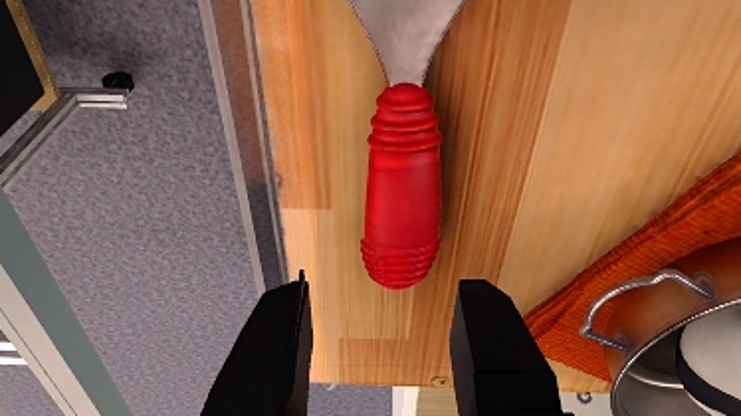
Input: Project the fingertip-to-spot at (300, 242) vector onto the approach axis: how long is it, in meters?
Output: ~0.055 m
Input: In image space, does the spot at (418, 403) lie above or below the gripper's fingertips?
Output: Below
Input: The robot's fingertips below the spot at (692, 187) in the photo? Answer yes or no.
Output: Yes
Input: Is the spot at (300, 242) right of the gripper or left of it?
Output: Left
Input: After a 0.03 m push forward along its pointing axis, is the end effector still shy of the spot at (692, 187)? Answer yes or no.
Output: Yes
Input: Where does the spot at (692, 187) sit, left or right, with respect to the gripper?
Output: Right
